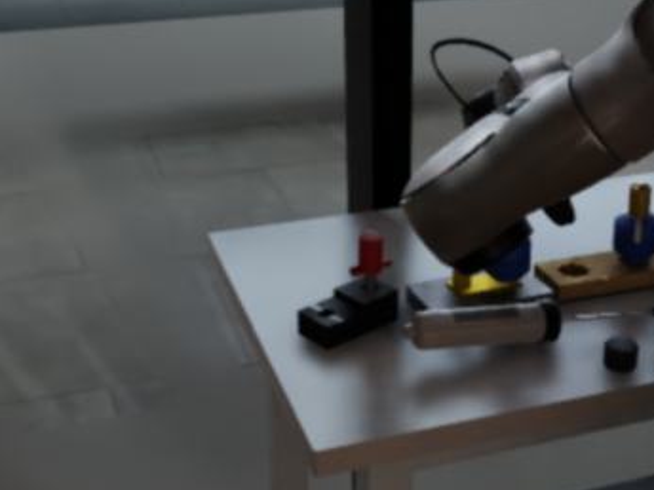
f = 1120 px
distance from camera to the valve key located at (x=367, y=257)?
1) 103.9 cm
2) 57.6 cm
3) 187.5 cm
1)
distance from camera to the tool block located at (x=341, y=320)?
1) 47.6 cm
2) 102.5 cm
3) 22.1 cm
2)
distance from camera to the point at (x=451, y=339)?
1) 46.7 cm
2) 429.0 cm
3) 97.8 cm
4) 204.9 cm
3)
distance from camera to the point at (x=424, y=344)?
1) 35.4 cm
2) 97.5 cm
3) 58.8 cm
2)
distance from camera to the point at (x=544, y=99)?
1) 64.8 cm
2) 30.1 cm
1)
distance from camera to the point at (x=586, y=342)?
1) 221.7 cm
2) 102.3 cm
2)
What's the depth of the point at (x=628, y=230) in this frame?
1) 110.0 cm
2) 61.8 cm
3) 34.8 cm
1)
